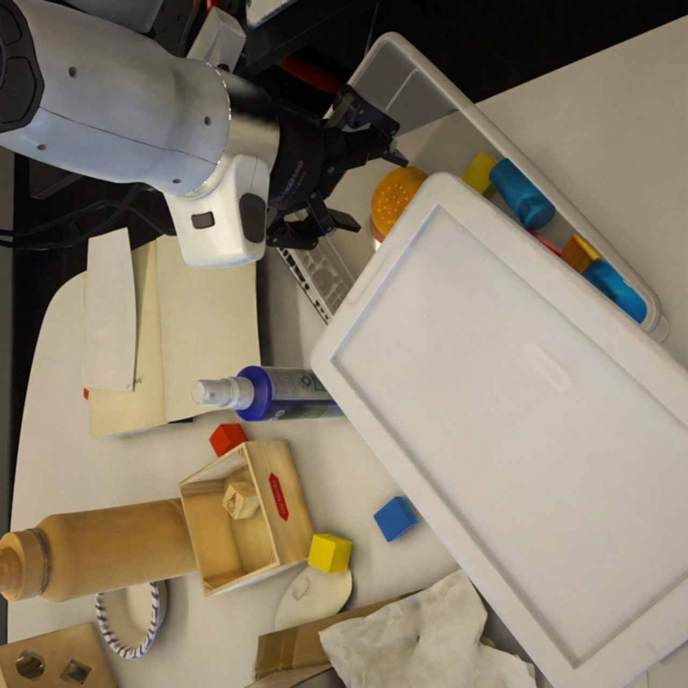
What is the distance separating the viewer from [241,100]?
439mm

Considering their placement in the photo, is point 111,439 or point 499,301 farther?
point 111,439

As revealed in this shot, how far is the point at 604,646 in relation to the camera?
419mm

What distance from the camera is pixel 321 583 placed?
729 mm

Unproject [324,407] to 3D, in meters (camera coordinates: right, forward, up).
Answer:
(-0.019, 0.667, -0.061)

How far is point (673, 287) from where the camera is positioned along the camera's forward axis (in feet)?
1.701

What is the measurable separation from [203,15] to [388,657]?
23.36 inches

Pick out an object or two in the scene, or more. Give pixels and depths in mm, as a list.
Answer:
- small wooden box (279, 547): 698 mm
- white bin lid (445, 310): 511 mm
- white paper (108, 341): 959 mm
- water bottle (127, 554): 748 mm

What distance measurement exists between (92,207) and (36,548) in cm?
34.7

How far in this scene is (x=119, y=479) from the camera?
1.001 m

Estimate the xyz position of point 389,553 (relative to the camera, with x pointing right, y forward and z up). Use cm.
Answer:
(4.4, 67.7, -20.5)

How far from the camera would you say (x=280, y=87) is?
870 millimetres

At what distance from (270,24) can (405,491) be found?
423mm

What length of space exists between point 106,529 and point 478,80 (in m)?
1.227

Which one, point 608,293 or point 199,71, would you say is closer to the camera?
point 199,71

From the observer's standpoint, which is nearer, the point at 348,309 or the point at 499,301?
the point at 499,301

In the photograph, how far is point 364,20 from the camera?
1748 millimetres

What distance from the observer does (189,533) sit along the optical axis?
81.0 centimetres
